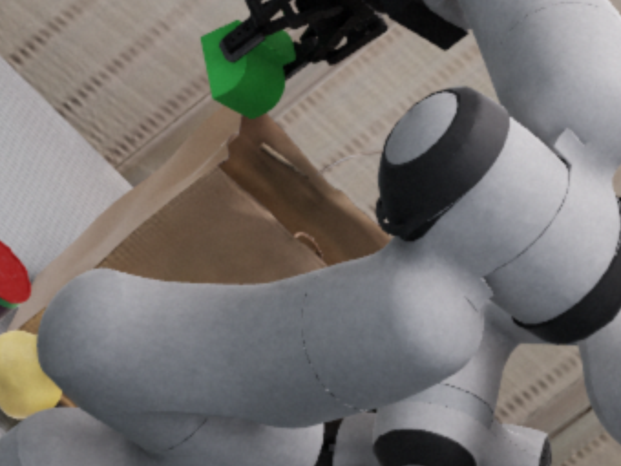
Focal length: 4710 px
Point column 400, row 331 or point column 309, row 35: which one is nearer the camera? Point column 400, row 331
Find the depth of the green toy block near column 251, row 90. 3.87 metres
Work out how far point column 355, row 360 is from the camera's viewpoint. 3.40 metres
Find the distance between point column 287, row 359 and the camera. 3.43 metres
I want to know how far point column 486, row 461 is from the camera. 3.88 metres
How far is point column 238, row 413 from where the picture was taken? 3.49 metres
